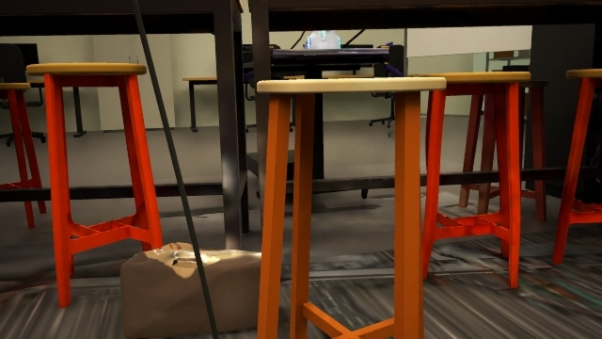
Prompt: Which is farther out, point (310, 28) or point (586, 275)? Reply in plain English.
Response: Of point (310, 28) and point (586, 275), the more remote from the camera is point (310, 28).

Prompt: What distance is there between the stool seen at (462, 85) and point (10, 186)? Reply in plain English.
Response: The distance separating the stool seen at (462, 85) and point (10, 186) is roughly 6.6 feet.

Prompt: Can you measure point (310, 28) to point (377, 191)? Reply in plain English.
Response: distance from point (310, 28) to point (377, 191) is roughly 3.9 feet

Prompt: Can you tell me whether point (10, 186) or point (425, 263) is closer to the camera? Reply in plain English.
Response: Out of point (10, 186) and point (425, 263), closest to the camera is point (425, 263).

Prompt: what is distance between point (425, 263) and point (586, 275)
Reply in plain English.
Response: A straight line from point (425, 263) to point (586, 275) would be 1.7 feet long.

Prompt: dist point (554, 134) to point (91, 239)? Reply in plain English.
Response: Point (554, 134) and point (91, 239) sit about 7.5 feet from each other.

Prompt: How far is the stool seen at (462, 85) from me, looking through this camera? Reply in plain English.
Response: From the lens, the stool seen at (462, 85) is about 4.9 feet away.

